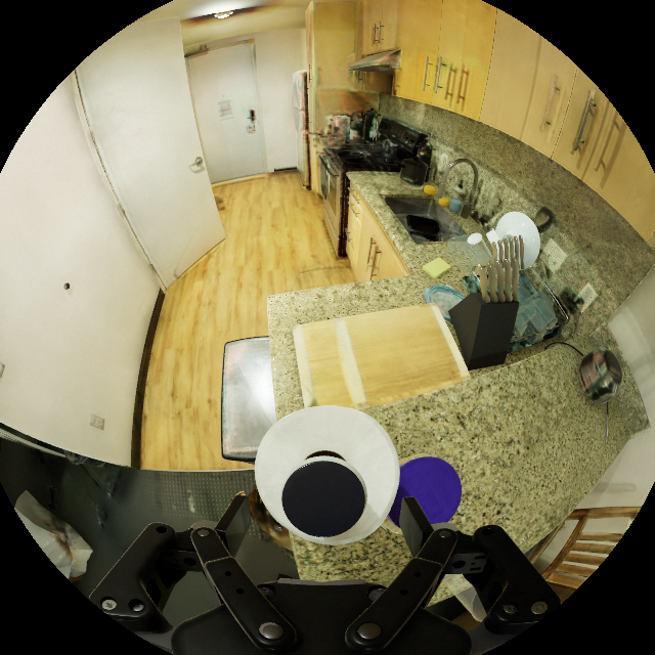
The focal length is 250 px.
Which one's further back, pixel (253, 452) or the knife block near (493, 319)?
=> pixel (253, 452)
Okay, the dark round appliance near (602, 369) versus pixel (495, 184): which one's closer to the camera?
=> dark round appliance near (602, 369)
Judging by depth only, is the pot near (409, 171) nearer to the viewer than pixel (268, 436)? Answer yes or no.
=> No.
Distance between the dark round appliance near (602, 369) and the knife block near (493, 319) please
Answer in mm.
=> 433
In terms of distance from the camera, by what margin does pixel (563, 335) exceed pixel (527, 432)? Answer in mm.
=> 289
